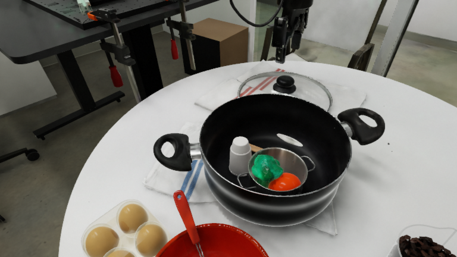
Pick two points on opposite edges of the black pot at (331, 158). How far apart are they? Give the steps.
Actual span ~ 30.5 cm
Edge pixels: (156, 140), (346, 172)
Span in pixels = sqrt((346 - 156)**2 + (172 - 140)**2) = 193 px
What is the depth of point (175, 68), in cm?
231.1
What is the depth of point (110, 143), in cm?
56.3
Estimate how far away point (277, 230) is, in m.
0.401
